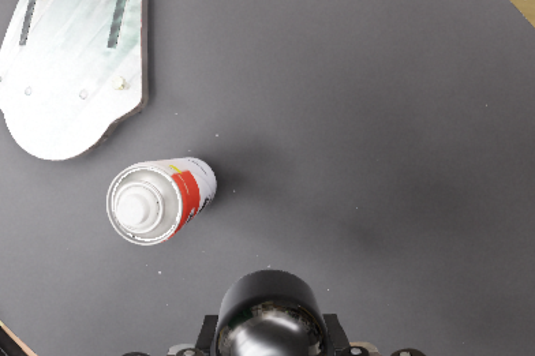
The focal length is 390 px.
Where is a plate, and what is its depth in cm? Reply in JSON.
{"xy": [55, 36], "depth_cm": 33.2}
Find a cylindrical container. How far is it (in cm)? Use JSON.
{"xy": [167, 197], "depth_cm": 22.8}
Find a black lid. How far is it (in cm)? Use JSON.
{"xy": [283, 311], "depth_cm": 15.3}
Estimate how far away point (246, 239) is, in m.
0.378
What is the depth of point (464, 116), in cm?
35.6
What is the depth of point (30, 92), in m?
0.340
